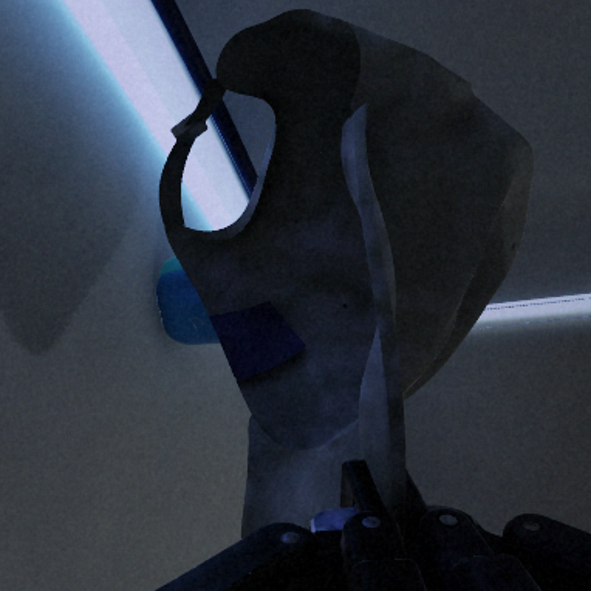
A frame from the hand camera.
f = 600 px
I want the one farther from the camera, the grey cap located at (365, 280) or the spot at (395, 472).
[A] the spot at (395, 472) [B] the grey cap located at (365, 280)
[B]
Distance of the spot at (450, 112) from the lens?
[A] 0.211 m [B] 0.408 m
[A]
Seen from the camera, which is farther off, the spot at (169, 277) or the spot at (455, 291)?
[A] the spot at (455, 291) [B] the spot at (169, 277)
[B]
depth check: the spot at (283, 23) vs the spot at (568, 553), which is farther
[A] the spot at (283, 23) [B] the spot at (568, 553)
[A]
Please report the distance between the lens and the spot at (262, 458).
[A] 0.448 m [B] 0.268 m
[B]
